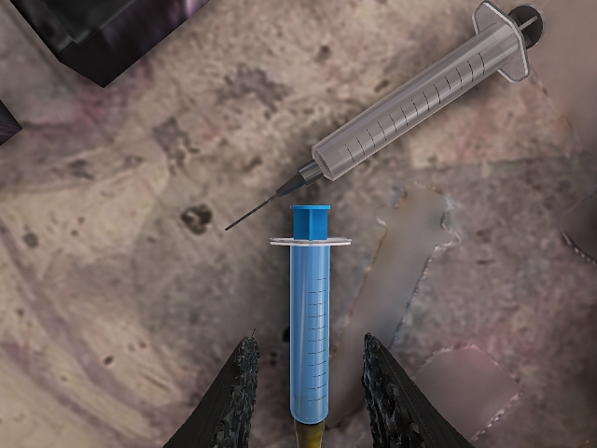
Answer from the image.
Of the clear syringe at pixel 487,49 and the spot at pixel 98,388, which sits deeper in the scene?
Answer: The spot at pixel 98,388 lies farther out.
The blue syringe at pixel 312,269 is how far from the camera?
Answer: It's about 98 mm away.
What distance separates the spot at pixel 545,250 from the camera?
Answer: About 113 mm.
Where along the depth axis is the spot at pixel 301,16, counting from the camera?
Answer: 106 mm, roughly.
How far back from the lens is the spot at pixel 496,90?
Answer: Looks like 108 mm.
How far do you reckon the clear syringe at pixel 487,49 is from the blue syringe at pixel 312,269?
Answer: About 95 mm apart.
